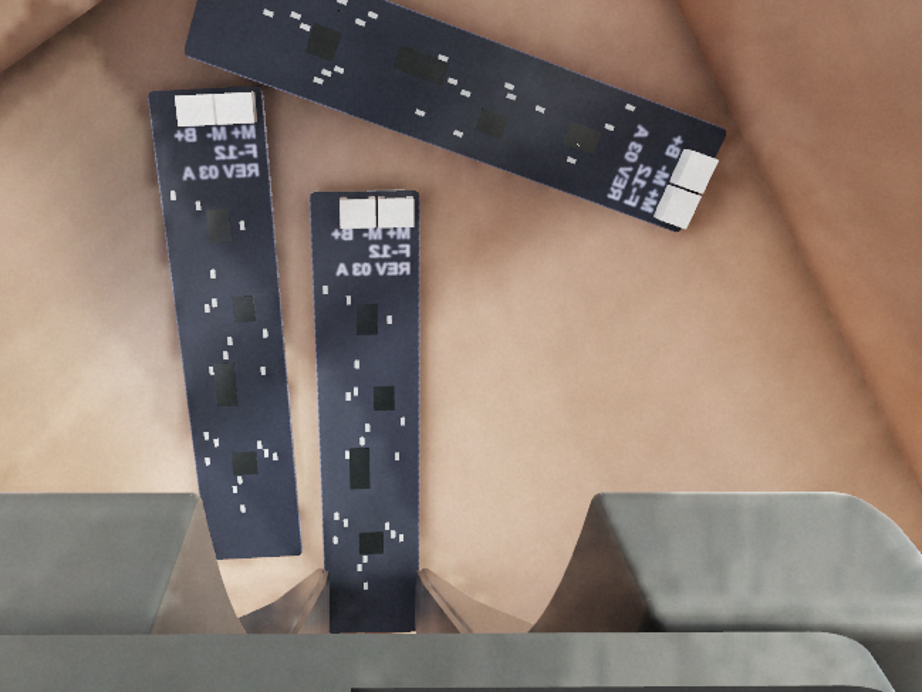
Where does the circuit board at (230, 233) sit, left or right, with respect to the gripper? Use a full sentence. The circuit board at (230, 233) is positioned to the gripper's left.
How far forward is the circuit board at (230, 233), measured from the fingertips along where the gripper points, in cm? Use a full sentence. In the pointing direction, the distance still to close between the jaws and the circuit board at (230, 233) is 1.8 cm.
